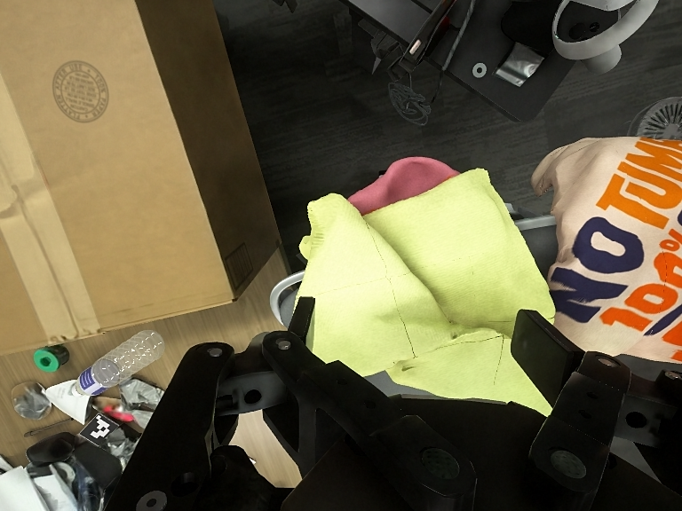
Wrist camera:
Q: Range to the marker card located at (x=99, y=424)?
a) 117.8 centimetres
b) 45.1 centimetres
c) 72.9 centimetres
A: c) 72.9 centimetres
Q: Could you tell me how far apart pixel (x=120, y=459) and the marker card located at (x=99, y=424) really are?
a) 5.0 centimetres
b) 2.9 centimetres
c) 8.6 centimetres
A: c) 8.6 centimetres
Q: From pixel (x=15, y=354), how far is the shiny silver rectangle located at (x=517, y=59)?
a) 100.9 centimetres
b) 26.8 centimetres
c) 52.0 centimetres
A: a) 100.9 centimetres
